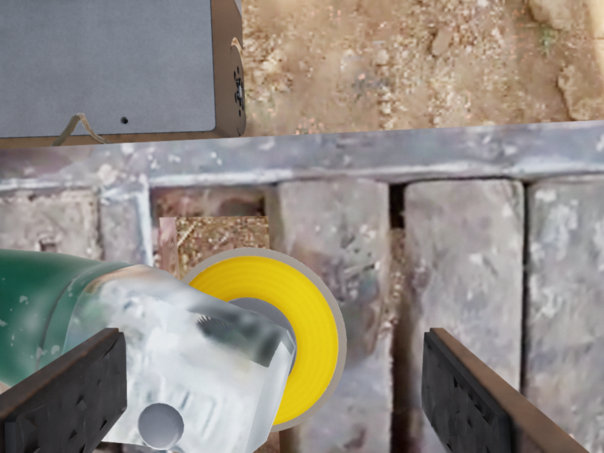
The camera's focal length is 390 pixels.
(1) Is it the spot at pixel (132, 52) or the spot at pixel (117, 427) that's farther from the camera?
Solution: spot at pixel (132, 52)
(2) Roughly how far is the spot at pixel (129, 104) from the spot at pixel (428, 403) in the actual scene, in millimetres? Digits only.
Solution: 631
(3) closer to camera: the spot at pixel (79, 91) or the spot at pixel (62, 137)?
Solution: spot at pixel (62, 137)
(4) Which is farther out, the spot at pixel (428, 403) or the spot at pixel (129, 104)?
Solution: spot at pixel (129, 104)
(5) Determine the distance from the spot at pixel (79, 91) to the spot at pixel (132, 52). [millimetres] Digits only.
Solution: 103
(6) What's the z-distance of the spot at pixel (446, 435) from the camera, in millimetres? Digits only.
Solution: 95
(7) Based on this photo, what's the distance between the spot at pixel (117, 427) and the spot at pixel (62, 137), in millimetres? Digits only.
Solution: 319
